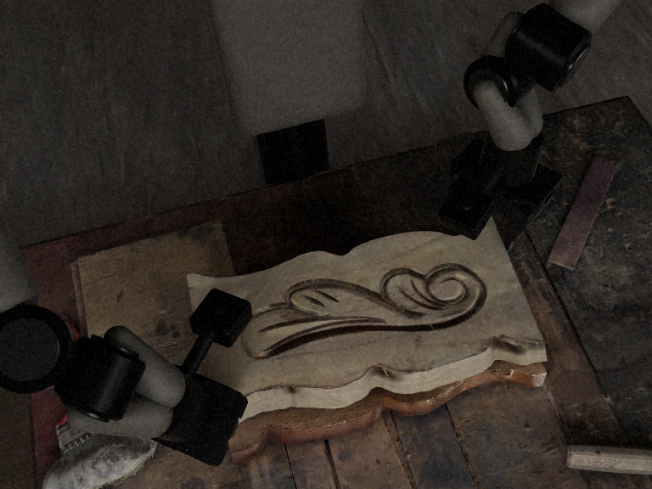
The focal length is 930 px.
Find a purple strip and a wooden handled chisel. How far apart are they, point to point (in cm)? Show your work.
Purple strip: at (598, 171), depth ≈ 111.9 cm
Wooden handled chisel: at (582, 455), depth ≈ 88.0 cm
Difference in the image plane ≈ 30.2 cm
Depth difference = 111.9 - 88.0 = 23.9 cm
Straight-line distance = √(difference in the image plane² + depth difference²) = √(30.2² + 23.9²) = 38.5 cm
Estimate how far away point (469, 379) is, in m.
0.947
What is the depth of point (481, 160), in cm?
93.9
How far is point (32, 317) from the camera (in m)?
0.668
